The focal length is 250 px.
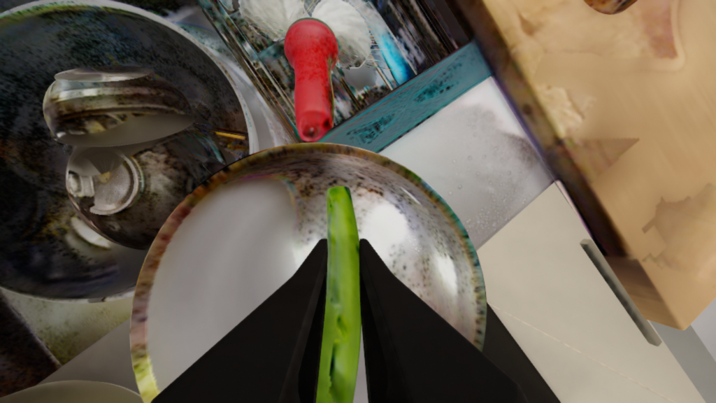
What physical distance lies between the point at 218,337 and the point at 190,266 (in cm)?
5.0

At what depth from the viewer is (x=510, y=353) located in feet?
2.41

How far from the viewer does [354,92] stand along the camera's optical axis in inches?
15.59

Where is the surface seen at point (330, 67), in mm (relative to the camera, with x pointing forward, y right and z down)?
(223, -25, -121)

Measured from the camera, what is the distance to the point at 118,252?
1.051ft

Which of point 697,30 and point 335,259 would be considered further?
point 697,30

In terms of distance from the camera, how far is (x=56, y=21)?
0.27 m

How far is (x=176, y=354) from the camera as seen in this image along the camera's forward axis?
117 millimetres

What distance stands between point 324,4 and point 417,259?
9.92 inches

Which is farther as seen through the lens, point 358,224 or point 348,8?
point 348,8

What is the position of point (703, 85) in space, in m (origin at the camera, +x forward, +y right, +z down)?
(0.210, 0.294, -0.099)

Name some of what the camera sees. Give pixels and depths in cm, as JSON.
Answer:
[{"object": "teal sink rack", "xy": [420, 96], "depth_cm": 19.5}]

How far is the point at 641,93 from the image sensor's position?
19.9 cm

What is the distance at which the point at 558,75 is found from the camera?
18.8 cm

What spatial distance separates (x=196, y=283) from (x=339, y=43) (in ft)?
0.78

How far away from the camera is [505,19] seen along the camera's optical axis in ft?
0.60

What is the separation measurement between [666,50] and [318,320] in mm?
340

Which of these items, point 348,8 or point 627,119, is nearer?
point 627,119
